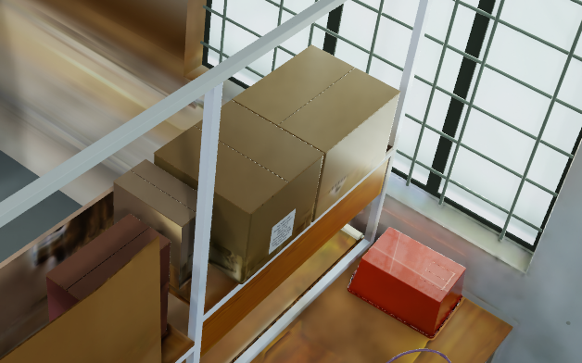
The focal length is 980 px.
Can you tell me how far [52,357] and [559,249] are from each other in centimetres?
164.4

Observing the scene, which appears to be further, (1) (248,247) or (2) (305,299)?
(2) (305,299)

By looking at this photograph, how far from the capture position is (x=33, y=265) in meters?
2.690

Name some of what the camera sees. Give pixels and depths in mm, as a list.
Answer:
- red plastic bin (423,298): 2939 mm
- carton (354,109): 2638 mm

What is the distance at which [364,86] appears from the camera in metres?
2.721

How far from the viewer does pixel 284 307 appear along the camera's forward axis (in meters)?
3.003

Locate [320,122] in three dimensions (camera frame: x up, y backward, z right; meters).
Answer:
(0.156, -2.581, 0.077)

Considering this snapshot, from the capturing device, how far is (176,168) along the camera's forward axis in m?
2.393

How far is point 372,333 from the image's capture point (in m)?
2.982

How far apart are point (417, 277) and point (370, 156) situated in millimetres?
440

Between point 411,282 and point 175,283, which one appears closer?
point 175,283

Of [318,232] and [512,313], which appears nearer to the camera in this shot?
[318,232]

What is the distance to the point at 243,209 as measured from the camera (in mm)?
2310

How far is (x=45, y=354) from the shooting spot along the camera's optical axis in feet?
6.042

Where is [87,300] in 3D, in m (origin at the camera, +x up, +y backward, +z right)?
(-0.227, -1.868, -0.388)

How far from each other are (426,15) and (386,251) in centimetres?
78.1

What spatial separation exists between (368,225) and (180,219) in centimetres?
103.0

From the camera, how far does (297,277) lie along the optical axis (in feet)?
10.170
